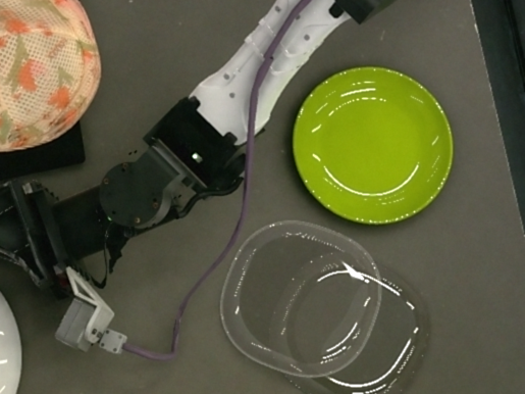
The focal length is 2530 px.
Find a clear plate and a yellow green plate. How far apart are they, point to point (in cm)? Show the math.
Clear plate: at (363, 380), depth ≈ 234.6 cm
Yellow green plate: at (373, 116), depth ≈ 241.9 cm
Offset across the image ≈ 24.6 cm
Depth offset = 241.9 - 234.6 = 7.3 cm
Straight-line distance = √(offset across the image² + depth offset²) = √(24.6² + 7.3²) = 25.7 cm
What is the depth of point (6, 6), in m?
2.384
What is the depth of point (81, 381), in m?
2.344
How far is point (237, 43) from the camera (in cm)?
243.3
